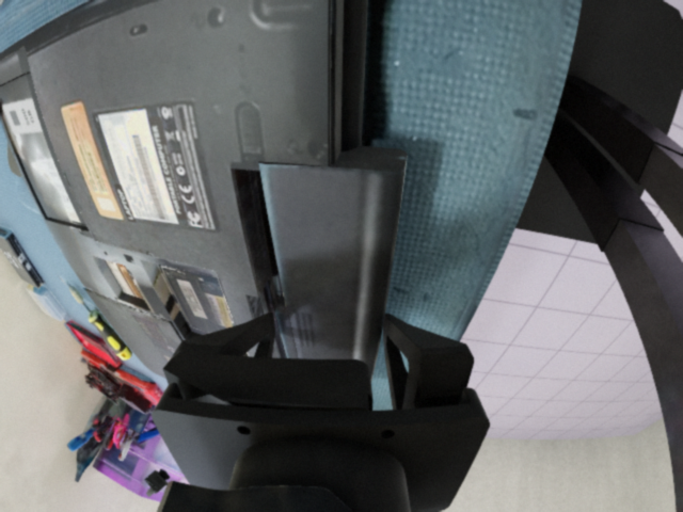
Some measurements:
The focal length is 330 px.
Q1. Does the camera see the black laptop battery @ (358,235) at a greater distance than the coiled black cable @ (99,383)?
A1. nope

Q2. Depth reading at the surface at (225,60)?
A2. 89 mm

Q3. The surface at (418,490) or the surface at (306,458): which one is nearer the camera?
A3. the surface at (306,458)

